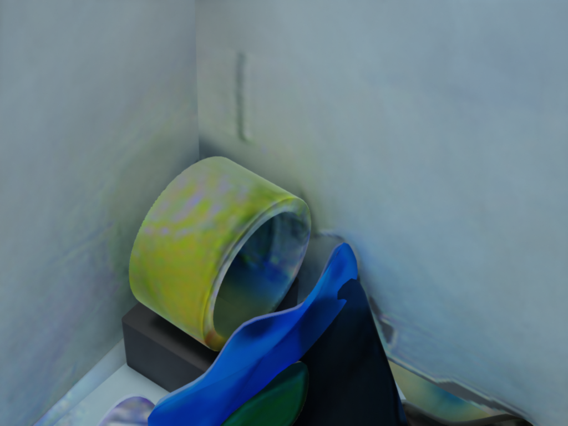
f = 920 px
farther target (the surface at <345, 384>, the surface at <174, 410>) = The surface at <345, 384>.
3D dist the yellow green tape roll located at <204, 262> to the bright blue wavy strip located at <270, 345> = 2.0 inches.
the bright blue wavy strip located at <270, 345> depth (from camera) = 16.8 inches.
